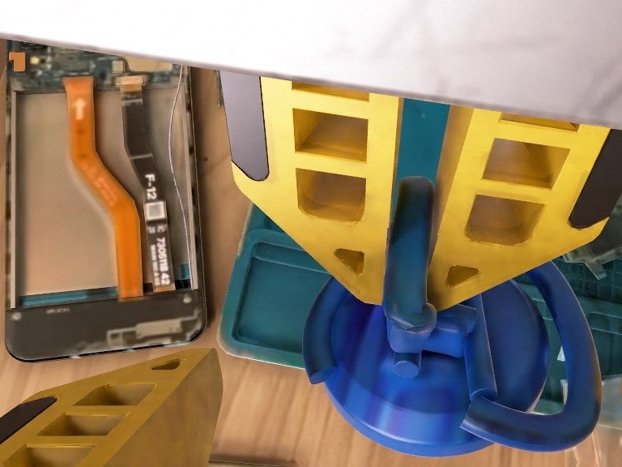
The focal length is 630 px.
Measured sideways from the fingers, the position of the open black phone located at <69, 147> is 0.137 m to the left.
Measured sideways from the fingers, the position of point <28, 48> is 0.158 m to the left.
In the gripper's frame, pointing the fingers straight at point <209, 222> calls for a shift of 0.083 m to the left and 0.031 m down.
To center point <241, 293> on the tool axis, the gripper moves 0.067 m to the left and 0.050 m down.
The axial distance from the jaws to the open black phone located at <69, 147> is 0.127 m.
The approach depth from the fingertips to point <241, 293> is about 0.095 m.
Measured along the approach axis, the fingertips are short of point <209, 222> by 0.119 m.
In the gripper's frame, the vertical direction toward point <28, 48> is up.
